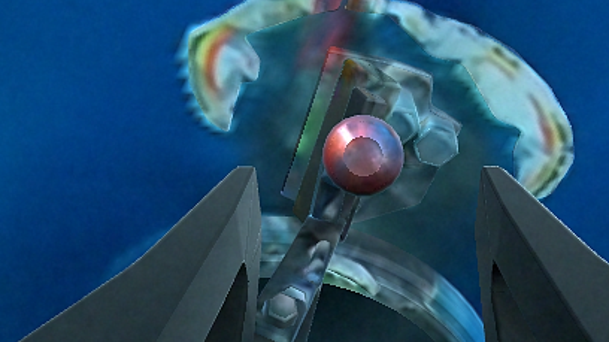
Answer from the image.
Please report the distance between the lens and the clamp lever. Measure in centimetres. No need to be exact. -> 12 centimetres.
